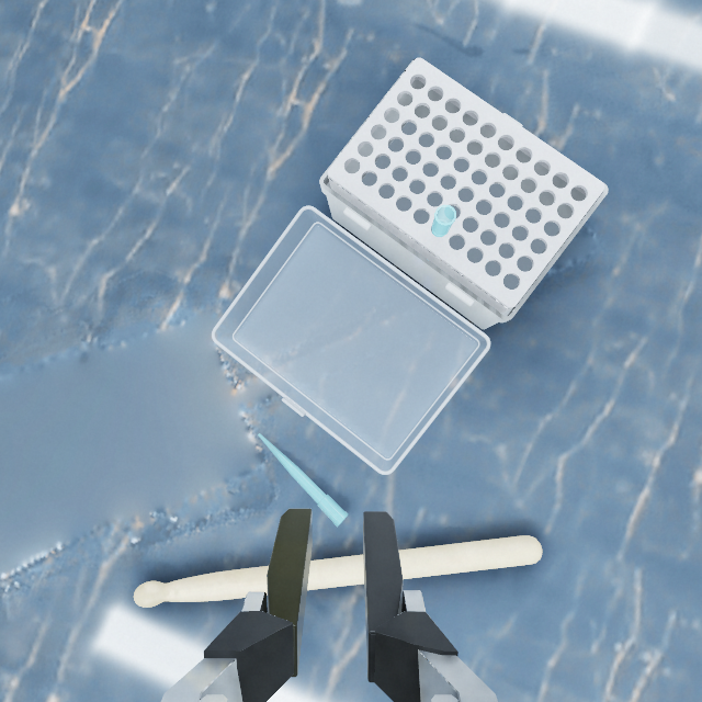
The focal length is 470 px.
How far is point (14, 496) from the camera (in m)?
0.286
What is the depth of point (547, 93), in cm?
28.8
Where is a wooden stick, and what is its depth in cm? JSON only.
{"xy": [465, 553], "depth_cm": 25.6}
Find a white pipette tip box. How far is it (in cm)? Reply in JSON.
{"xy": [425, 149], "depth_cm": 23.0}
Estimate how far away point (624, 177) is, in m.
0.281
